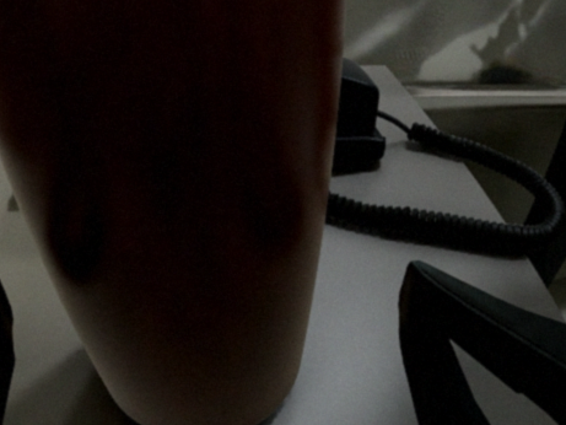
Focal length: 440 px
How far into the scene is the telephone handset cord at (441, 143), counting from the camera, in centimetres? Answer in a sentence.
I'd estimate 24.3 cm.
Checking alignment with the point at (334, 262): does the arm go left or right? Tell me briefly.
Should be right.
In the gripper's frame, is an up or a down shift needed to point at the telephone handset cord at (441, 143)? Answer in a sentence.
It's down.
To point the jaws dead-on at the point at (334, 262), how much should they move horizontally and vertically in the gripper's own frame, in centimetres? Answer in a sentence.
It's 5.8 cm right and 5.0 cm down in the gripper's frame.
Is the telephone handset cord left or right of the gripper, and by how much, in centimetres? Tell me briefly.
Around 14.4 cm right.
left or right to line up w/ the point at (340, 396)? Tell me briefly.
Right, judging by the image.
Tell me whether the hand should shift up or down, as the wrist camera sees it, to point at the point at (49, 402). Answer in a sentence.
Camera frame says down.
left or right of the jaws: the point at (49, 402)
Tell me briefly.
Going by the photo, left.
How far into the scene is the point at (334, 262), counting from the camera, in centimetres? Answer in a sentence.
I'd say 18.4 cm.
